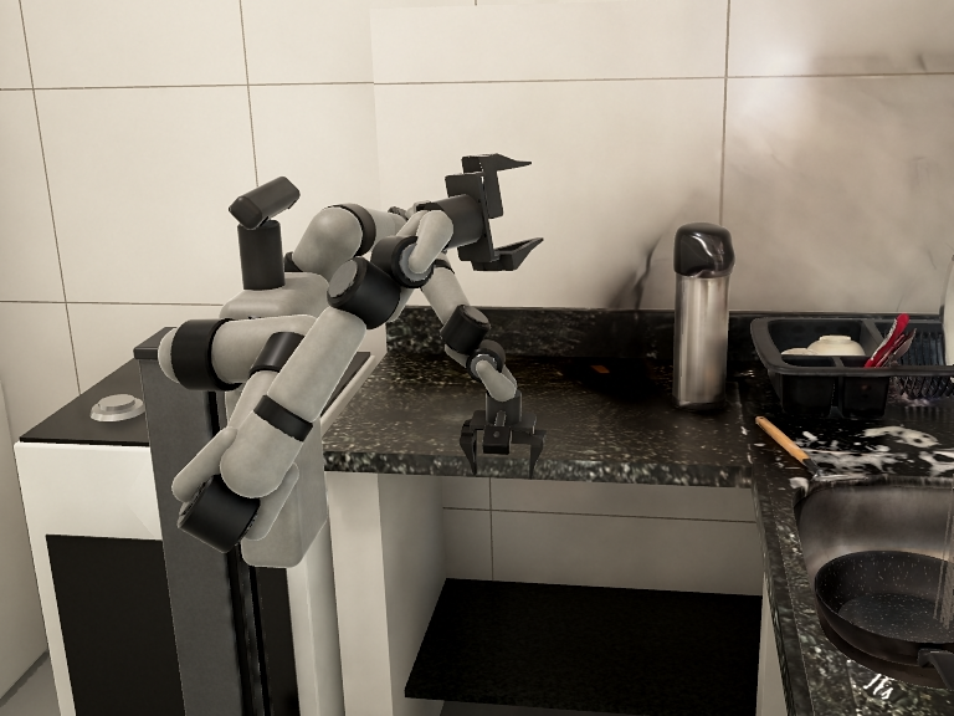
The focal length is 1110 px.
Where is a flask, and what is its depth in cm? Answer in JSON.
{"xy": [699, 275], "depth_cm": 205.8}
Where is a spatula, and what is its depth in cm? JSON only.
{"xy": [789, 446], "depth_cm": 194.3}
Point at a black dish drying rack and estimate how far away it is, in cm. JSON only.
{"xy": [796, 373], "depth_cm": 204.4}
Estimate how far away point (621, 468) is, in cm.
193.6
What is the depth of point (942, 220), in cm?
229.4
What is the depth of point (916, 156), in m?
2.26
